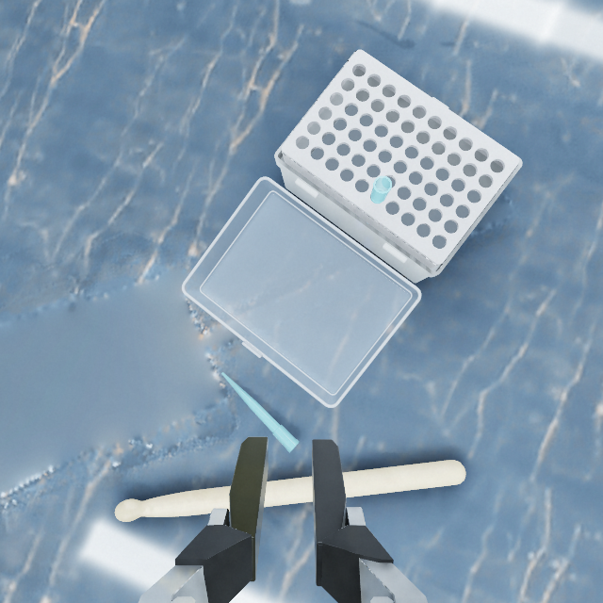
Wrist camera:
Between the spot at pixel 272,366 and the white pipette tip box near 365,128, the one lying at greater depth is the spot at pixel 272,366.
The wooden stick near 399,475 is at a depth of 256 mm.
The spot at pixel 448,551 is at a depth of 264 mm.
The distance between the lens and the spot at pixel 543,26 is 288 mm.
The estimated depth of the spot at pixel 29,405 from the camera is 286 mm.
